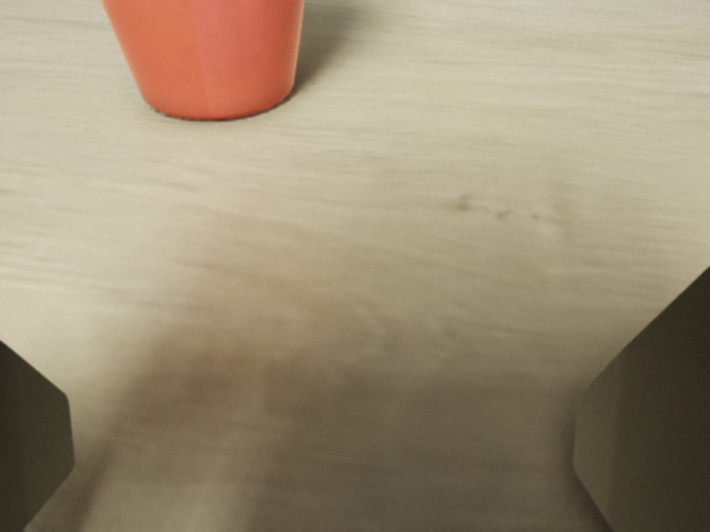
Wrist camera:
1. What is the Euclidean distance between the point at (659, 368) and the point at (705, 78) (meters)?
0.196 m
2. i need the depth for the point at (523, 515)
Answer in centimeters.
9.9 cm
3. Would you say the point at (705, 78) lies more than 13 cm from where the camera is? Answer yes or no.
yes
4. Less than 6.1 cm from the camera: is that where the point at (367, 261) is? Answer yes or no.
no
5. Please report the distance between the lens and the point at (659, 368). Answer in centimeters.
7.0 cm
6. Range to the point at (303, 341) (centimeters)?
12.7 cm
